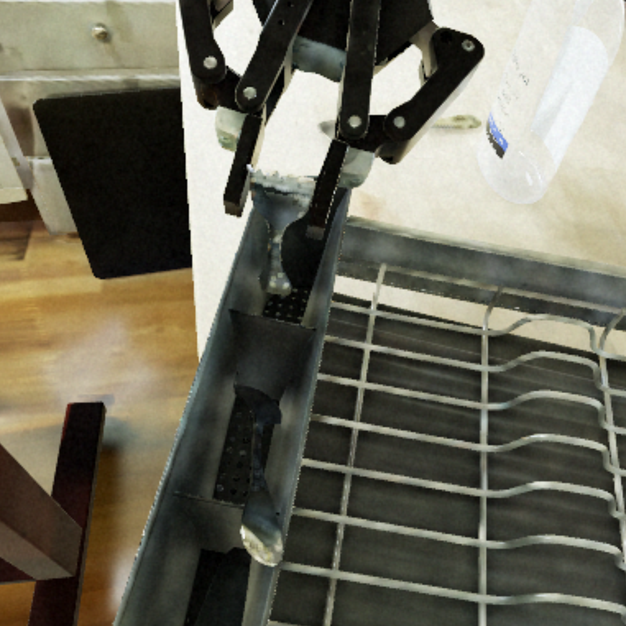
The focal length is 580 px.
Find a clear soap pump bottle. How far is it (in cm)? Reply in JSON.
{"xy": [541, 89], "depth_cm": 49.7}
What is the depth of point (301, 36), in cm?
24.0
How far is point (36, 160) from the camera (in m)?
1.392
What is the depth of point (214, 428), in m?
0.295
